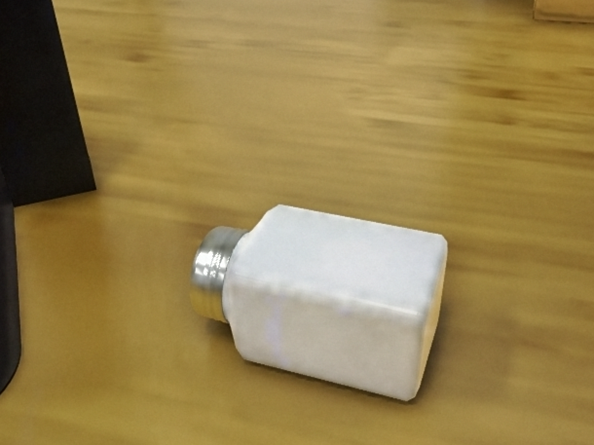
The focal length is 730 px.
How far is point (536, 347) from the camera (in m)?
0.22
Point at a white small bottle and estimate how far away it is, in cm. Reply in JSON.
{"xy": [293, 308], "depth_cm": 19.4}
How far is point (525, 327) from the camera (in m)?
0.22
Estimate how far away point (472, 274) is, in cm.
24.3
